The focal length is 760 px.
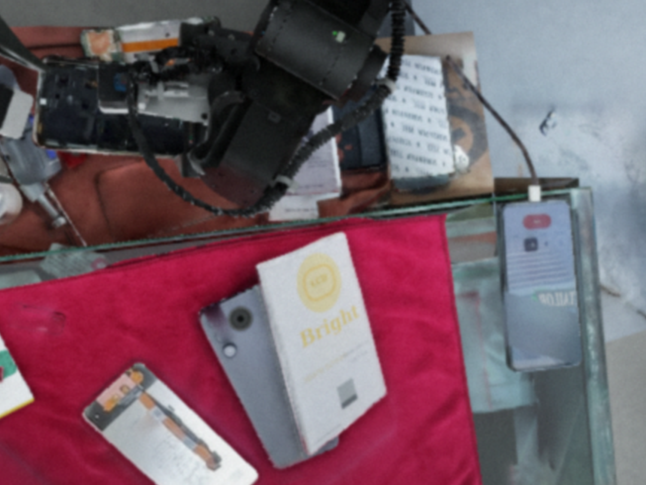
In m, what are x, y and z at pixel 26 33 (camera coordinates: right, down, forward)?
(-0.344, -0.242, 0.895)

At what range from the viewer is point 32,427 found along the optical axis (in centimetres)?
70.5

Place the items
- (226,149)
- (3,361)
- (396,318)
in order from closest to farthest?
(226,149), (3,361), (396,318)

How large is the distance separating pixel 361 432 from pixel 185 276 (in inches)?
9.19

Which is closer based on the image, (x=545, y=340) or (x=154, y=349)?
(x=154, y=349)

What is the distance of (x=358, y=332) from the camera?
2.420 ft

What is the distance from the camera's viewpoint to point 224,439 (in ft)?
2.42

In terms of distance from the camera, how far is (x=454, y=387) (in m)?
0.78

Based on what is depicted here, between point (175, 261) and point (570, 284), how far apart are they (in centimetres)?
40.6

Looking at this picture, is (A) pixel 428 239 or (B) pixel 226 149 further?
(A) pixel 428 239

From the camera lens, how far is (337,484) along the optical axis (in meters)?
0.76

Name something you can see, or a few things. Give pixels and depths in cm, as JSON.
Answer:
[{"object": "grey phone", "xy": [255, 360], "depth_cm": 73.1}, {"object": "charging phone", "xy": [533, 329], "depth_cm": 78.1}, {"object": "white lcd box", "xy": [315, 273], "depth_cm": 72.7}, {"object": "replacement screen", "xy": [214, 469], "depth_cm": 73.1}]

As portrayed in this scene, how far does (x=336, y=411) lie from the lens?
73.0 centimetres

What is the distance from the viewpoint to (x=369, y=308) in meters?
0.76

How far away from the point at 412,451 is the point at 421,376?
0.251 feet

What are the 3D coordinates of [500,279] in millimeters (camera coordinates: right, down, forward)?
(185, 39, 782)

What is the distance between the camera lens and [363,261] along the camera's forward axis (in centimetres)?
75.7

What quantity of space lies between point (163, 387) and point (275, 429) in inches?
4.48
